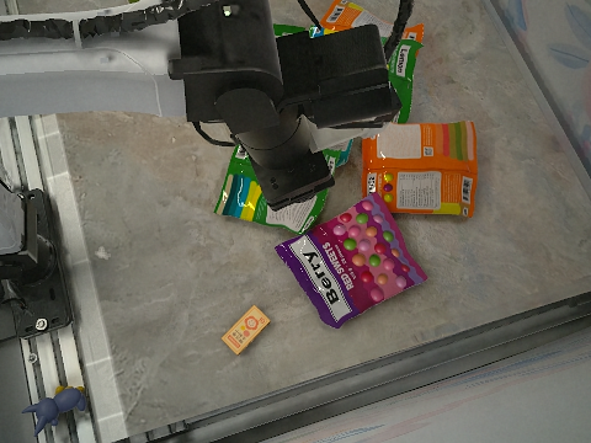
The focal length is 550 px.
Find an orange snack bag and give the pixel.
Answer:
(434, 175)

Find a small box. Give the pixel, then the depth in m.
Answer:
(238, 336), 0.706 m

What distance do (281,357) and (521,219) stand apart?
14.73 inches

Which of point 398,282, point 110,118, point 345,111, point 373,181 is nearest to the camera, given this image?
point 345,111

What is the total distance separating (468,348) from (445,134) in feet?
0.946

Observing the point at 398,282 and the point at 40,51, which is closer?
the point at 40,51

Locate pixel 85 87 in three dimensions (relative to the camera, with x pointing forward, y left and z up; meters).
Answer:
(0.336, 0.130, 0.083)

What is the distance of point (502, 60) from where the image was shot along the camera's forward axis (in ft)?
2.790

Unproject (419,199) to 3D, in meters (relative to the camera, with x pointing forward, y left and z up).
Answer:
(0.750, -0.164, 0.029)

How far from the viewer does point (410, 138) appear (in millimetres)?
759

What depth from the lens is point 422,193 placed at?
749 millimetres

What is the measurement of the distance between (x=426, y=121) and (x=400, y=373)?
35.8cm

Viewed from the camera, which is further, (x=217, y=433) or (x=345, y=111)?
(x=217, y=433)

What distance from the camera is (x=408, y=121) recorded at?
0.817 m

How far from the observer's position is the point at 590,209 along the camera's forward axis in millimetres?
777

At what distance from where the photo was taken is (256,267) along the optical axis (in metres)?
0.748

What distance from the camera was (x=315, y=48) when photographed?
397 millimetres

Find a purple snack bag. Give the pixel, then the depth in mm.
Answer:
[326,255], 721 mm

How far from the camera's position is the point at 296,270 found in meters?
0.729

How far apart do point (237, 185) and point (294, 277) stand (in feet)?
0.484
